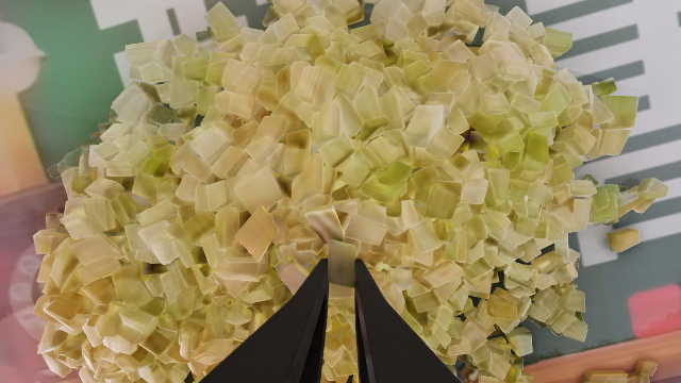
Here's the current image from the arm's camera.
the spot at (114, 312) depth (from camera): 13.4 centimetres
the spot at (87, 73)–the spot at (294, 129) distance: 16.5 centimetres
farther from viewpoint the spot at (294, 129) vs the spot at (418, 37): the spot at (418, 37)
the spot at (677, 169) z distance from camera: 16.5 centimetres
